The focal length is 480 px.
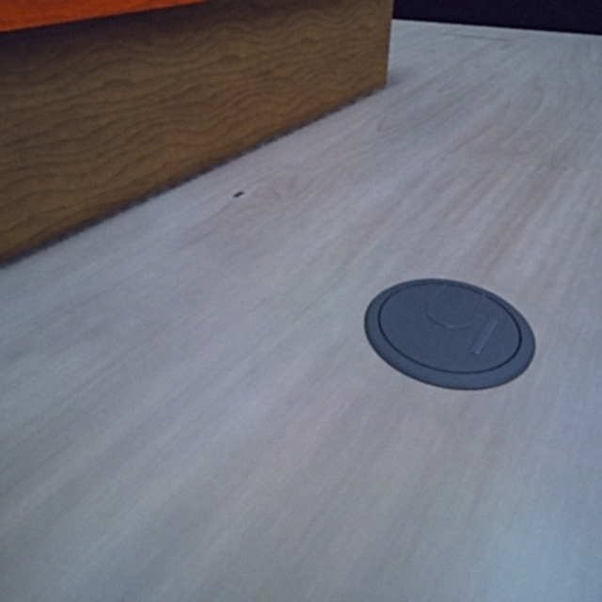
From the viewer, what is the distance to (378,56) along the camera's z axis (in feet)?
1.12

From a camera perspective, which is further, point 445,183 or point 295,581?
point 445,183

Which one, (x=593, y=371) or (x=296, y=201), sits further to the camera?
(x=296, y=201)

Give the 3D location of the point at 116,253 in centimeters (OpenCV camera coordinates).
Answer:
(-6.9, -1.8, 18.0)

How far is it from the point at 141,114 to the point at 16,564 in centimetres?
16.9

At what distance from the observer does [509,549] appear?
0.304 ft

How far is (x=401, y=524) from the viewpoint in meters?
0.10

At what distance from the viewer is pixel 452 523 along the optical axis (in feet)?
0.32

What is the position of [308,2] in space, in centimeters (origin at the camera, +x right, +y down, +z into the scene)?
(0.4, -16.1, 26.1)

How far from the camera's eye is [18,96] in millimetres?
160

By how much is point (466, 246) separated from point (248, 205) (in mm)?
92

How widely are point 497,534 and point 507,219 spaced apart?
13.6 centimetres

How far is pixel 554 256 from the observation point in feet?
0.57

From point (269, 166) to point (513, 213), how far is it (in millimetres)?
117

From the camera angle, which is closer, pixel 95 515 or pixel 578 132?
pixel 95 515

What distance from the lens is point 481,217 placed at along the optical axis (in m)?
0.20

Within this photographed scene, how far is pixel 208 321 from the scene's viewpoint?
0.15m
